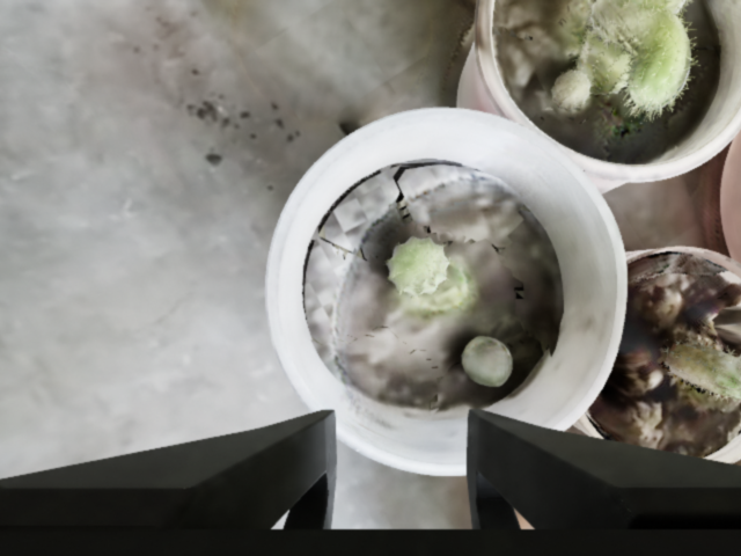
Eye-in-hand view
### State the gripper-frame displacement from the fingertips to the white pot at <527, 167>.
Right 1.6 inches; up 1.9 inches; forward 3.6 inches

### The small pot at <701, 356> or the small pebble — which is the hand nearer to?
The small pebble

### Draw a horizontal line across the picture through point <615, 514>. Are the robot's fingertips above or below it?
Above

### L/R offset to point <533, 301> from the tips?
Right 1.8 inches

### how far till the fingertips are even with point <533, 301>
Approx. 3.8 inches

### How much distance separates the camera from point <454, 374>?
Approx. 8.5 inches

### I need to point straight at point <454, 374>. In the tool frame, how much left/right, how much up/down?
Right 0.7 inches; down 0.9 inches

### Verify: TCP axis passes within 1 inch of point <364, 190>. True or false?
False

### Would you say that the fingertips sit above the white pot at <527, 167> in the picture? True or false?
False

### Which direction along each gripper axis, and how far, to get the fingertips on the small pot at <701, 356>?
Right 4.2 inches; down 0.7 inches; forward 3.6 inches

